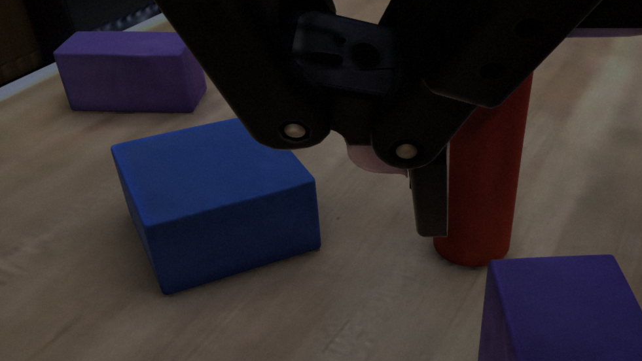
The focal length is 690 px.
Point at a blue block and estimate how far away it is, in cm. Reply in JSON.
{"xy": [238, 209], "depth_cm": 29.2}
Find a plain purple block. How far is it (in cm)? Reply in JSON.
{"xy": [158, 82], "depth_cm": 42.0}
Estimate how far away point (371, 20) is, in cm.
57.0
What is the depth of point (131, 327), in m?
0.285
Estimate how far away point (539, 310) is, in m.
0.181
